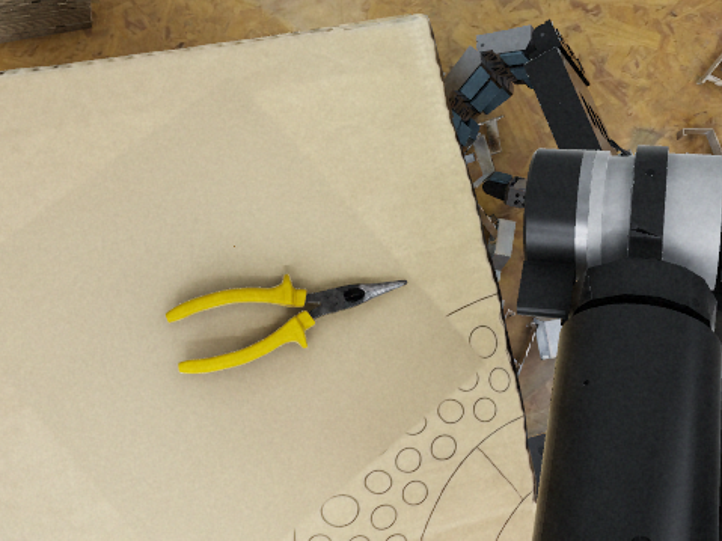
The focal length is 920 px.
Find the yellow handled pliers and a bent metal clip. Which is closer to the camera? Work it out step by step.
Yellow handled pliers: pixel (330, 300), depth: about 69.4 cm
Bent metal clip: pixel (487, 165), depth: about 94.7 cm
Comparison: 69.4 < 94.7
Answer: yellow handled pliers
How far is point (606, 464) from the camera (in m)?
0.394
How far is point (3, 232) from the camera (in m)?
0.694
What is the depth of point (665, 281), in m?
0.448
